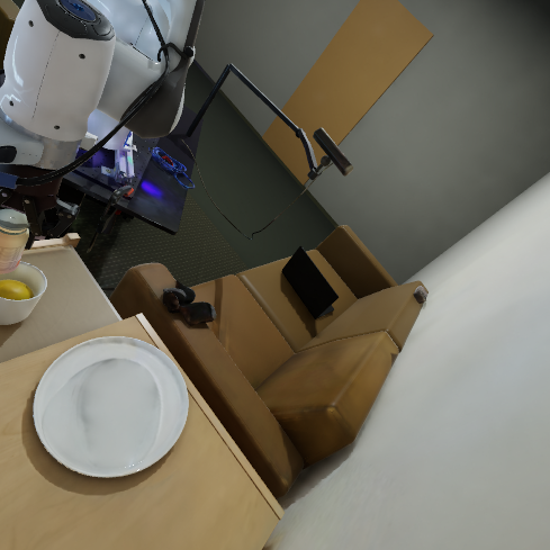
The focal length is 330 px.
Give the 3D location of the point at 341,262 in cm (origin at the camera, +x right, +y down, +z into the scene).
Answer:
(47.6, -8.1, 231.7)

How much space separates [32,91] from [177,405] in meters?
0.584

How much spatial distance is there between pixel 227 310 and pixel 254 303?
7.33 inches

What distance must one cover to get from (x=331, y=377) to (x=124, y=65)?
88.3cm

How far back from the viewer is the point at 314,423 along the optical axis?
0.849 meters

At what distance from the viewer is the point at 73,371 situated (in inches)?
25.37

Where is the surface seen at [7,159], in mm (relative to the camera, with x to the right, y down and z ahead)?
(-294, -128, 392)

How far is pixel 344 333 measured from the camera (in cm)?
144.8

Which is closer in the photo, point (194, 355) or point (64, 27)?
point (64, 27)

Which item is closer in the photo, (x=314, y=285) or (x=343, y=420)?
(x=343, y=420)

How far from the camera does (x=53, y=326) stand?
0.723 meters

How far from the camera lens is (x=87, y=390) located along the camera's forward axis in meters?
0.637

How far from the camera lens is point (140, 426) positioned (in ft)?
2.129

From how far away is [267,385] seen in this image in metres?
1.195

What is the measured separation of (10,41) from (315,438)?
35.45 inches

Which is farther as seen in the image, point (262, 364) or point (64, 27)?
point (262, 364)

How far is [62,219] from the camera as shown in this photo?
51.2cm

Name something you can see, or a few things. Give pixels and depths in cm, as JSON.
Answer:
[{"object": "black laptop", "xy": [310, 292], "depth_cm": 171.2}, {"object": "bottle", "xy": [0, 260], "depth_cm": 53.9}, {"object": "white cup", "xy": [7, 316], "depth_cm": 64.3}, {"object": "white plate", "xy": [98, 395], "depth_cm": 64.3}]
